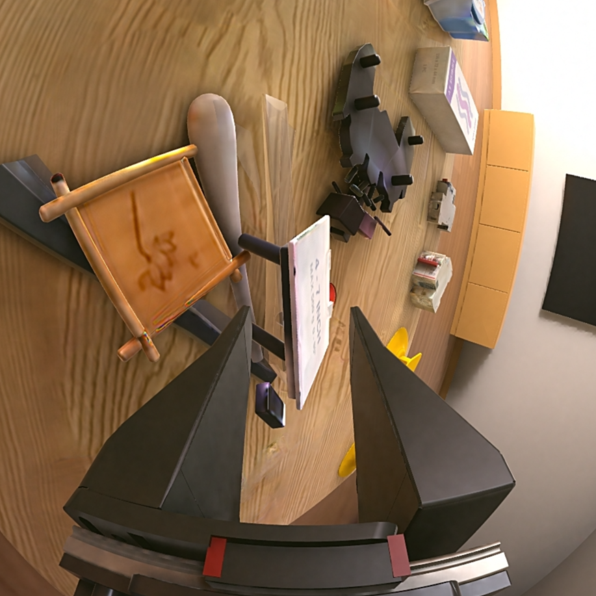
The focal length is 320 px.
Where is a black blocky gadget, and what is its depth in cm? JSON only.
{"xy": [339, 205], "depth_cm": 22.9}
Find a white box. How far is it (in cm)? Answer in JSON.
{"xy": [444, 80], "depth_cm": 27.4}
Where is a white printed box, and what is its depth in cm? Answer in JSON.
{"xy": [310, 251], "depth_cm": 16.4}
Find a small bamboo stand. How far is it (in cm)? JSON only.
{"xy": [121, 225], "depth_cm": 11.3}
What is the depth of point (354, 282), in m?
0.309
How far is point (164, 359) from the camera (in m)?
0.173
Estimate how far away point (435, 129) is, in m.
0.360
